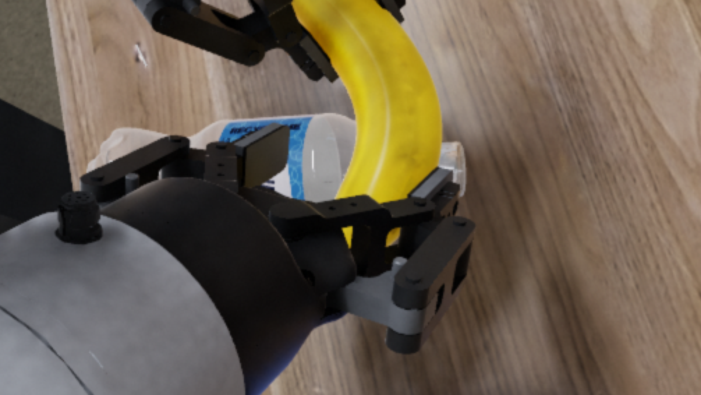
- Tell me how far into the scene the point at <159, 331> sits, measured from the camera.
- about 8.1 inches
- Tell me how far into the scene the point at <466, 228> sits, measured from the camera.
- about 12.4 inches
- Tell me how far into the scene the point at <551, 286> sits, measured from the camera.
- about 18.7 inches
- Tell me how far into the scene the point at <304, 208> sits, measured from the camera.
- about 11.8 inches
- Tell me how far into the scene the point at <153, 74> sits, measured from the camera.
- about 22.9 inches
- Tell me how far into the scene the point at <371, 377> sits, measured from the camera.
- about 19.4 inches
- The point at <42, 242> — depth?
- about 8.4 inches
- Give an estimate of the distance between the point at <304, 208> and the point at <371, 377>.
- about 8.6 inches
